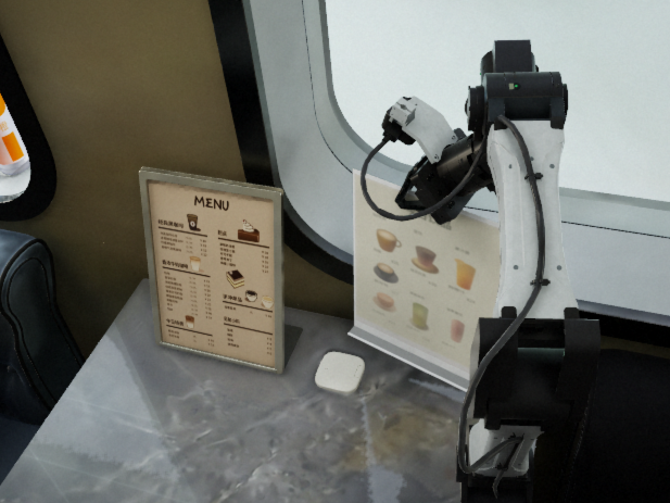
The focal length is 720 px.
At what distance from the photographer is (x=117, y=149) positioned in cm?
107.7

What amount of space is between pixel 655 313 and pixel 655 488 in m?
0.23

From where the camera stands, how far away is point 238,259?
1052 millimetres

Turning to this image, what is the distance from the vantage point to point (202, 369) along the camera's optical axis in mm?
1131

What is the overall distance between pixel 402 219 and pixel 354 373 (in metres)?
0.45

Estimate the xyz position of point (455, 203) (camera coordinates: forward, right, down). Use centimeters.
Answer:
(78.3, 13.0, -5.2)

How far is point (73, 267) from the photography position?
4.401 ft

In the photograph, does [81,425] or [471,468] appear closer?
[471,468]

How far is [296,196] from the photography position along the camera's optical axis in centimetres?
107.7

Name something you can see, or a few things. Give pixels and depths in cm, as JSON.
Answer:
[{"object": "menu stand", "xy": [216, 258], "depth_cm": 106.4}, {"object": "white rounded square", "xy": [327, 376], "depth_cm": 109.2}]

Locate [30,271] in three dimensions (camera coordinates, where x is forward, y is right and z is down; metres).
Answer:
(1.290, -0.541, 0.035)

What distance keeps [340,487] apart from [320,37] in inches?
25.81

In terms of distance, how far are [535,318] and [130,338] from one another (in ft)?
2.63

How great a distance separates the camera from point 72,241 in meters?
1.28

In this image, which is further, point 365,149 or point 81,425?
point 365,149

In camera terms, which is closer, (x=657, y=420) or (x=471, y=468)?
(x=471, y=468)

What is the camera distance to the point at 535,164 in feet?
2.00

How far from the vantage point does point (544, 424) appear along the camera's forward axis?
63.1 centimetres
